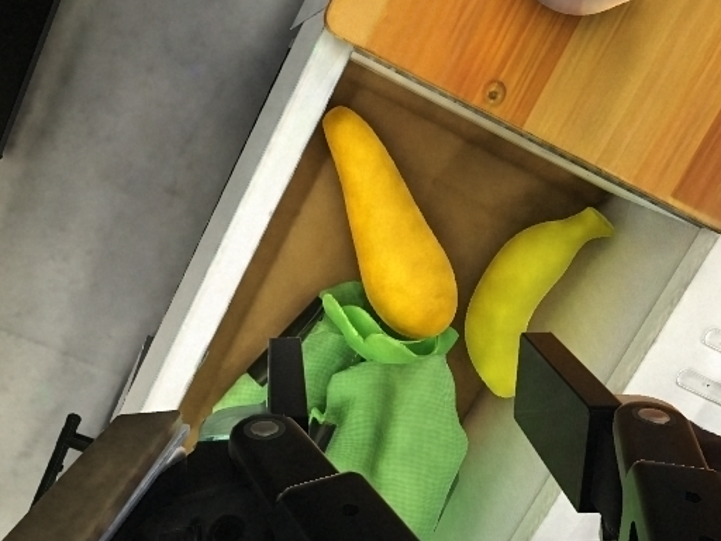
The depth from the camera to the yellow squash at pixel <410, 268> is 31.6 cm.
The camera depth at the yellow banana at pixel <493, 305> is 35.2 cm.
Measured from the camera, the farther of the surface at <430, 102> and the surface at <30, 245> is the surface at <30, 245>.
